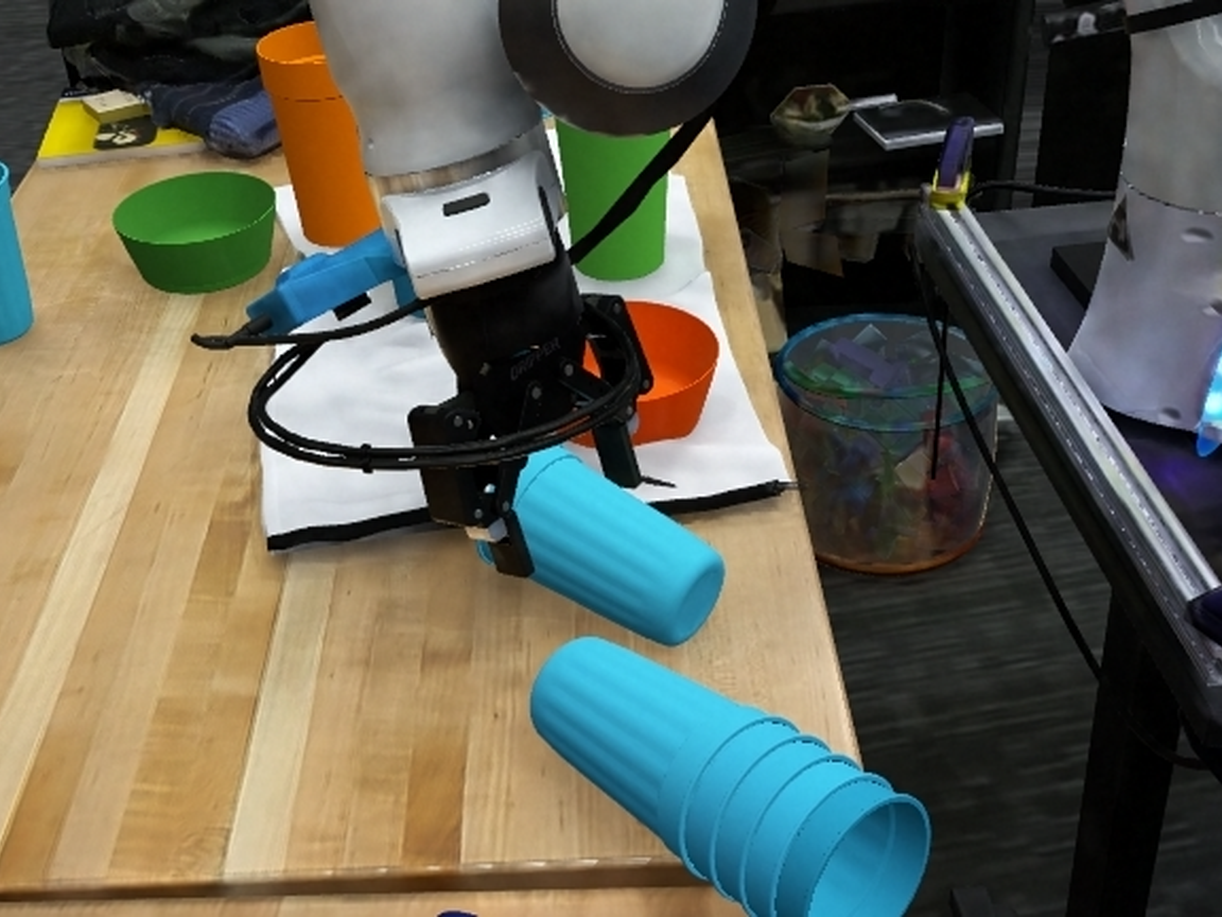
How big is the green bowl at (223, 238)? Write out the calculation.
True span ≈ 10.9 cm
Opposite edges: (119, 233), (273, 233)
Span in the image = 273 - 119 = 154 px
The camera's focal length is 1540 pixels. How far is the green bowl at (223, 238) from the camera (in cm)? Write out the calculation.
Depth = focal length · true span / span in the image = 1540 · 10.9 / 154 = 109.0 cm
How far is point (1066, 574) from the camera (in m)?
2.382
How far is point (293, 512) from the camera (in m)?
0.873
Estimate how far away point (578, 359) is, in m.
0.783
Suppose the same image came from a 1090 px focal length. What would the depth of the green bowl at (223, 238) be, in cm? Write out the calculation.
Depth = focal length · true span / span in the image = 1090 · 10.9 / 154 = 77.1 cm
